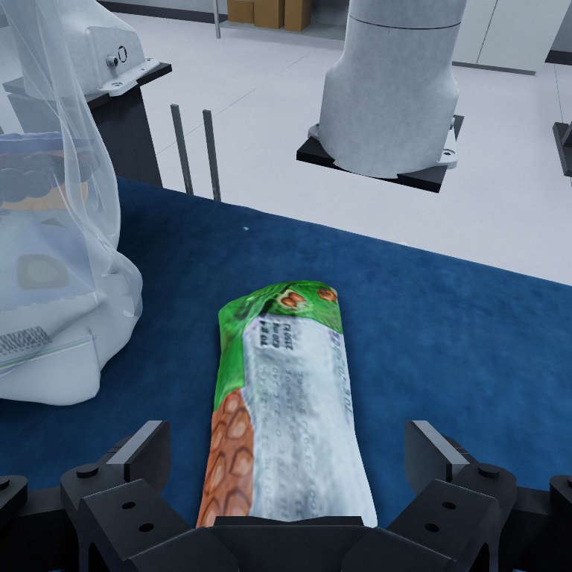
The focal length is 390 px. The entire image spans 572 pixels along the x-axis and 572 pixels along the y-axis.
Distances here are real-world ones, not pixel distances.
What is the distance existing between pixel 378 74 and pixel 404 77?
2.4 cm

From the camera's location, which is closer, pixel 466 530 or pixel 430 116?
pixel 466 530

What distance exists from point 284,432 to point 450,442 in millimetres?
94

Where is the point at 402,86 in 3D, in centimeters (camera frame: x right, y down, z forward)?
(11.4, -19.6, 38.5)

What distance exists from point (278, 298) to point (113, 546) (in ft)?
0.702

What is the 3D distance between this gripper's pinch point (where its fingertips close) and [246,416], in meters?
0.064

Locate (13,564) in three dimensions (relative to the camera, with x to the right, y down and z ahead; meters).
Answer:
(-0.061, 0.063, 0.089)

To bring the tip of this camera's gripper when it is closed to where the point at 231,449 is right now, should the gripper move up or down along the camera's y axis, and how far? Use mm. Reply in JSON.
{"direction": "down", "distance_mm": 25}

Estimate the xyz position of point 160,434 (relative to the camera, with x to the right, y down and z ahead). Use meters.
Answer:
(-0.042, 0.050, 0.132)

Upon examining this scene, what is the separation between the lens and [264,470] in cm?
19.0

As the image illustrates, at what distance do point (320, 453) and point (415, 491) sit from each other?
7.7 centimetres

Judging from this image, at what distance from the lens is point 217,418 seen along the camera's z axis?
0.224m

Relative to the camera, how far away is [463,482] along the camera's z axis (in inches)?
3.70

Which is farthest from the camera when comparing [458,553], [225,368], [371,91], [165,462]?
[371,91]

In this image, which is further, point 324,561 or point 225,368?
point 225,368

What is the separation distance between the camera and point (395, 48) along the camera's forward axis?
14.37 inches

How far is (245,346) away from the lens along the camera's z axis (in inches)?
9.39

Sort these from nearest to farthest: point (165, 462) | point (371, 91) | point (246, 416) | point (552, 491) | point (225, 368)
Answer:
point (552, 491) → point (165, 462) → point (246, 416) → point (225, 368) → point (371, 91)

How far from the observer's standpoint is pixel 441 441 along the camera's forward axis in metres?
0.121

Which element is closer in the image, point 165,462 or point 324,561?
point 324,561

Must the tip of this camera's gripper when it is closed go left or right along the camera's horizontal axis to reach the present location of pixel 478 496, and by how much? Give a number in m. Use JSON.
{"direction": "right", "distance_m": 0.038}

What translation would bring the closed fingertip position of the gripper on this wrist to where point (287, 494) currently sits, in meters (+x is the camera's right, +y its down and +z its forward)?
(0.000, 0.040, 0.037)

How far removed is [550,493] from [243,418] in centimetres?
14.5

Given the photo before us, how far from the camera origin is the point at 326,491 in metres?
0.190

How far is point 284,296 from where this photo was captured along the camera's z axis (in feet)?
0.908

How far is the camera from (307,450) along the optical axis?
0.200 metres

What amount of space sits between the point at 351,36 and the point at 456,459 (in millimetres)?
406
